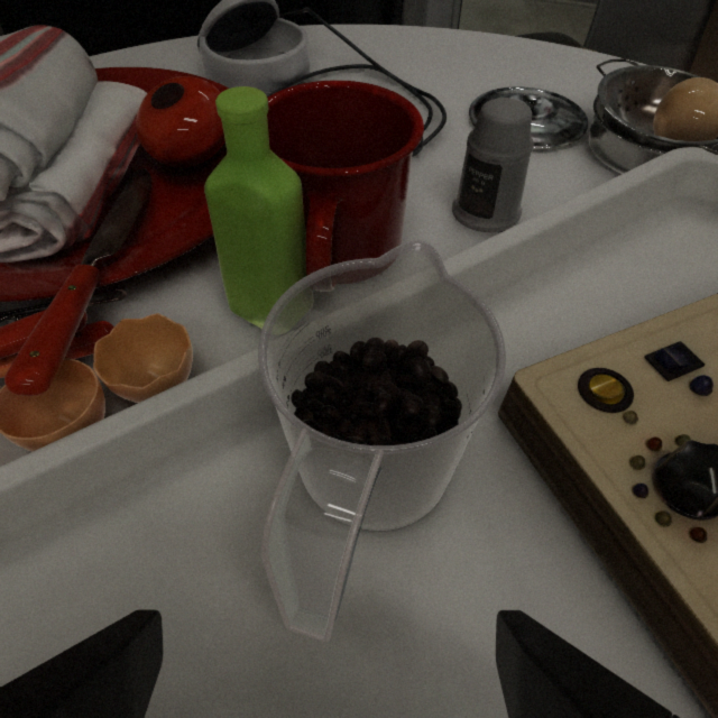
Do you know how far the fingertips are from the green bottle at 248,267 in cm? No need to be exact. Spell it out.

Twenty centimetres

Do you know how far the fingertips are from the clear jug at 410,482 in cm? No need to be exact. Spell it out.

Nine centimetres

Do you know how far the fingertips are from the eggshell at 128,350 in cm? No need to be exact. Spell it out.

Twenty-two centimetres

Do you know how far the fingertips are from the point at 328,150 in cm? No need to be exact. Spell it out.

Thirty centimetres

